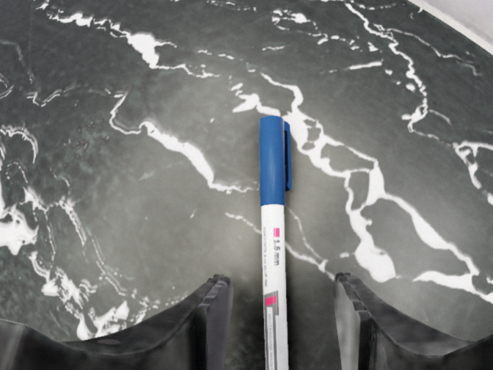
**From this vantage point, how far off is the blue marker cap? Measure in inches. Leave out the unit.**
6.3

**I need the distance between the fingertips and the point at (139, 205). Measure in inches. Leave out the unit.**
3.2

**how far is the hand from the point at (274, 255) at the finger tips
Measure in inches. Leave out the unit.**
0.8

